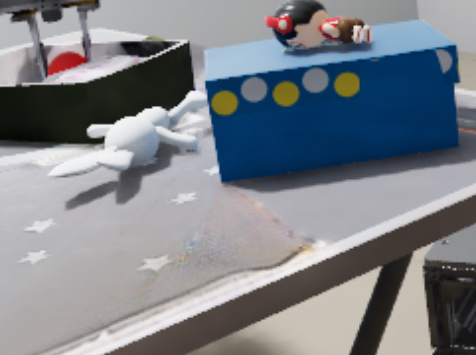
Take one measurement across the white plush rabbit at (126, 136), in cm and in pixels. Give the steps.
Physical size ≈ 4.7 cm
Endpoints: (121, 120), (137, 165)
Size in the image = √((137 − 121)² + (165 − 120)²) = 48 px
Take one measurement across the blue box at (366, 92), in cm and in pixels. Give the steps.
Physical size ≈ 22.0 cm
Endpoints: (209, 116), (459, 79)
Size in the image = √((459 − 209)² + (116 − 79)²) = 253 px
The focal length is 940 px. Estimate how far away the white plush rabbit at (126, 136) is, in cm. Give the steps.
Depth = focal length × physical size ÷ size in the image = 940 × 4.7 ÷ 48 = 92.0 cm
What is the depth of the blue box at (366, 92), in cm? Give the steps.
Depth = focal length × physical size ÷ size in the image = 940 × 22.0 ÷ 253 = 81.7 cm
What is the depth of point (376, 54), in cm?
82.2
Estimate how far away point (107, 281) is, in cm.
67.3
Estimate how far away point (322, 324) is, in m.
2.068
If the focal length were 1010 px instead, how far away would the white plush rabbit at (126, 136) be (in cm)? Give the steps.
Depth = focal length × physical size ÷ size in the image = 1010 × 4.7 ÷ 48 = 98.9 cm
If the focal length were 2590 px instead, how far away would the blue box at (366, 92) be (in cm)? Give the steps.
Depth = focal length × physical size ÷ size in the image = 2590 × 22.0 ÷ 253 = 225.2 cm
